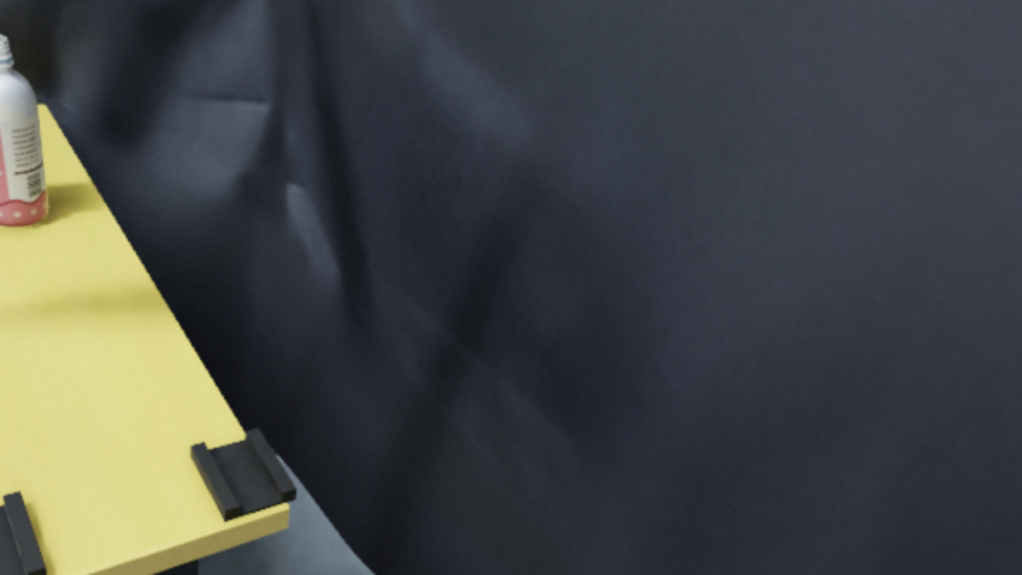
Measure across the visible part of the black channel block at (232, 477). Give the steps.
Real size ≈ 6.0 cm
Opposite edges: (208, 490), (276, 456)
Size in the image = √((276 − 208)² + (490 − 456)²) = 76 px
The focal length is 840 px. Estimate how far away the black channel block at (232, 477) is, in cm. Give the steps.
Depth = focal length × real size / size in the image = 840 × 6.0 / 76 = 66.3 cm
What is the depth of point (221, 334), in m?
1.582
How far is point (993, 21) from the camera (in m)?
0.555
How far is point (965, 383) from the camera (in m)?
0.613
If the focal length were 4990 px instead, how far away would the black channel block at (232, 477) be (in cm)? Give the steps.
Depth = focal length × real size / size in the image = 4990 × 6.0 / 76 = 393.9 cm
